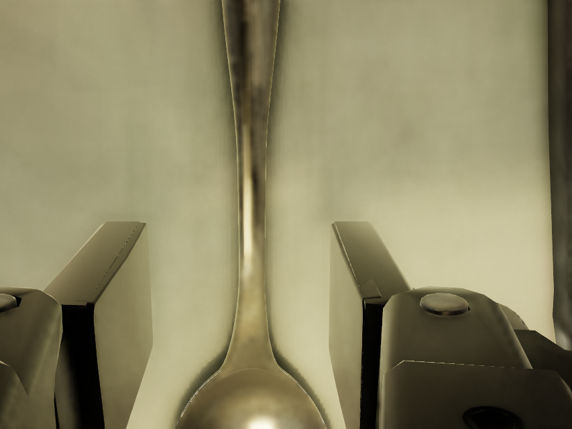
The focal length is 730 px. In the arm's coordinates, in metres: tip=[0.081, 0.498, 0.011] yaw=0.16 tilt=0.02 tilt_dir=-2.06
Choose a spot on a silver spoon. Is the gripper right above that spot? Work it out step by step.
Silver spoon: at (243, 384)
Going straight down, the gripper lands at: (244, 233)
Error right in the image ≈ -0.001 m
Error up in the image ≈ -0.038 m
Image right, in the arm's axes = (cos(yaw), sin(yaw)) = (cos(0.16), sin(0.16)) = (0.987, 0.159)
Image up, in the arm's axes = (-sin(yaw), cos(yaw)) = (-0.159, 0.987)
Move = error right × image right + error up × image up = -0.001 × (0.987, 0.159) + (-0.038) × (-0.159, 0.987) = (0.005, -0.038) m
Target = tip + move = (0.081, 0.498) + (0.005, -0.038) = (0.086, 0.460) m
Length of the move = √(0.005² + (-0.038)²) = 0.038 m
Lined up (within 0.02 m)? 0.038 ≥ 0.02, so no
